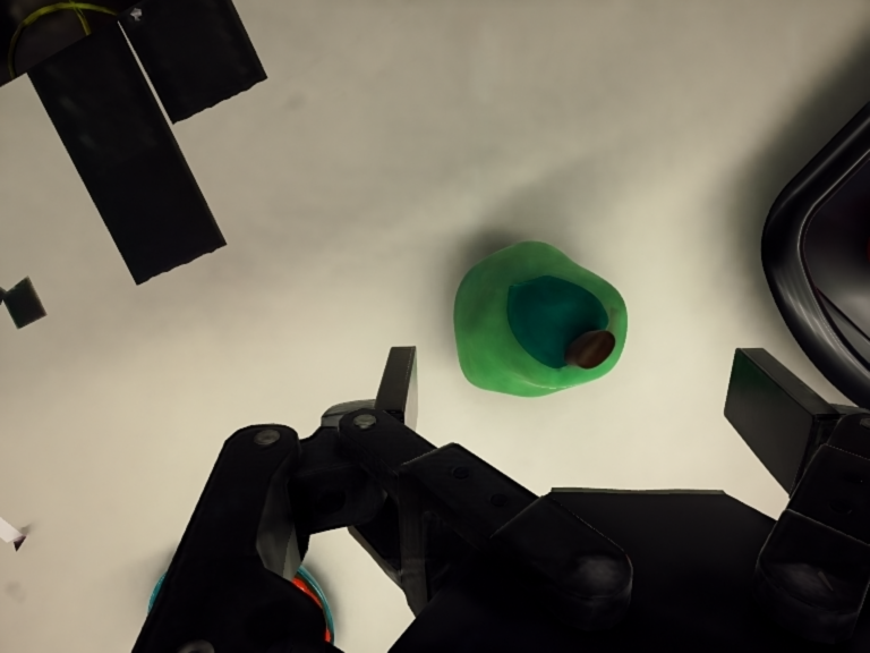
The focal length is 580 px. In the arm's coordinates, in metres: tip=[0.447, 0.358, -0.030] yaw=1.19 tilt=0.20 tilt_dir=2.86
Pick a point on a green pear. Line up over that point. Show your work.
Green pear: at (519, 310)
Going straight down, the gripper lands at: (552, 344)
Error right in the picture: about -0.010 m
Error up in the picture: about 0.010 m
Picture right, in the arm's axes = (cos(yaw), sin(yaw)) = (cos(1.19), sin(1.19)) = (0.372, 0.928)
Picture up, in the arm's axes = (-sin(yaw), cos(yaw)) = (-0.928, 0.372)
Move = error right * picture right + error up * picture up = -0.010 * (0.372, 0.928) + 0.010 * (-0.928, 0.372) = (-0.013, -0.006) m
Target = tip + move = (0.447, 0.358) + (-0.013, -0.006) = (0.434, 0.352) m
Length of the move = sqrt((-0.013)^2 + (-0.006)^2) = 0.014 m
Lined up before moving (within 0.02 m)? 0.014 < 0.02, so yes
